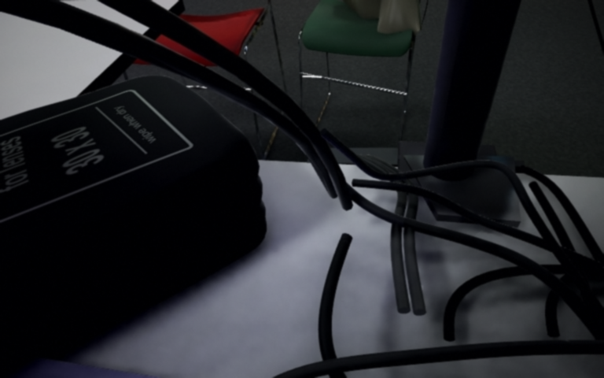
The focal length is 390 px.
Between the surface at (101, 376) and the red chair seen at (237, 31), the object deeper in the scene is the red chair seen at (237, 31).
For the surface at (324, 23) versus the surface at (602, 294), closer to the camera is the surface at (602, 294).
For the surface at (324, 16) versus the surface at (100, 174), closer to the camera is the surface at (100, 174).
